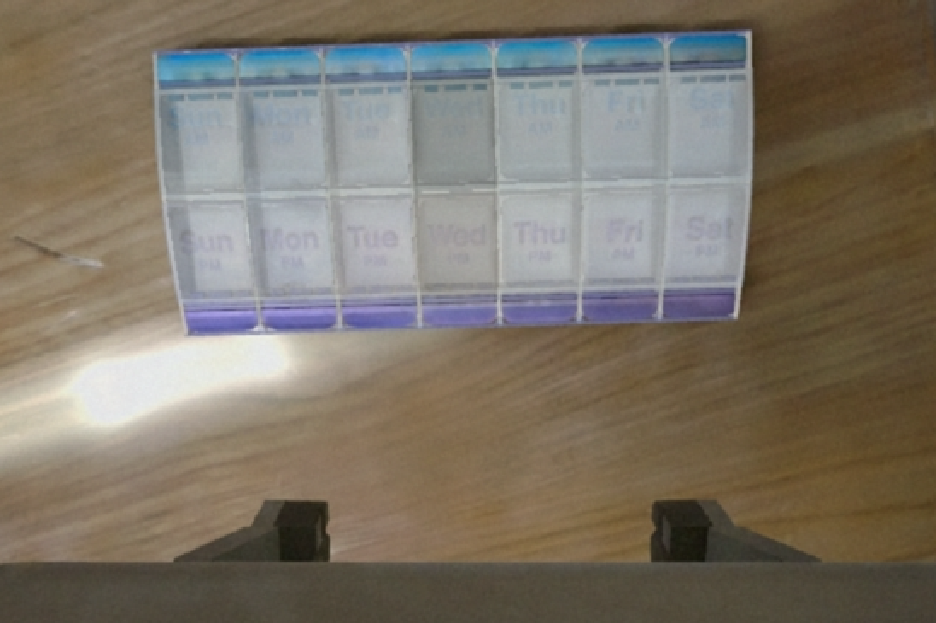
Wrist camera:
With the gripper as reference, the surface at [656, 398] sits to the right.
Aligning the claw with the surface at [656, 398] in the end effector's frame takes 7.9 cm to the right and 1.9 cm down.
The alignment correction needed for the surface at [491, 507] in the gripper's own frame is 0.7 cm to the right and 7.0 cm down.
